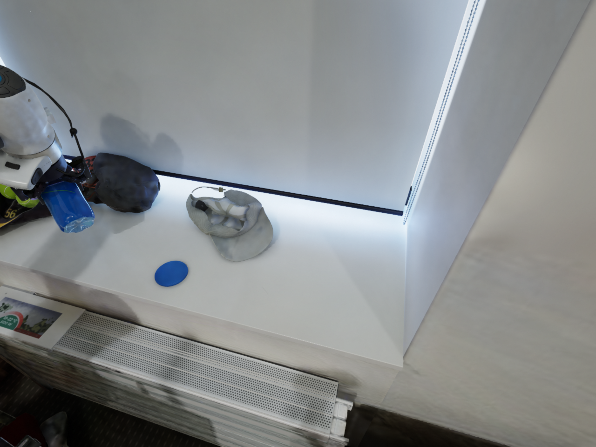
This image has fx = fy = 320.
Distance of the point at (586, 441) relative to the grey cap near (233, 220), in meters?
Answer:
0.943 m
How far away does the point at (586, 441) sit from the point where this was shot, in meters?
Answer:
0.651 m
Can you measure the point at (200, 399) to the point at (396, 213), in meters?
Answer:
0.700 m
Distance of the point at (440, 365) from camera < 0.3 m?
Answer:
no
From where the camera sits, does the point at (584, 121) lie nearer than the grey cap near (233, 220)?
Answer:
yes
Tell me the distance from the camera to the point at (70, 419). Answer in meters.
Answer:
1.228 m
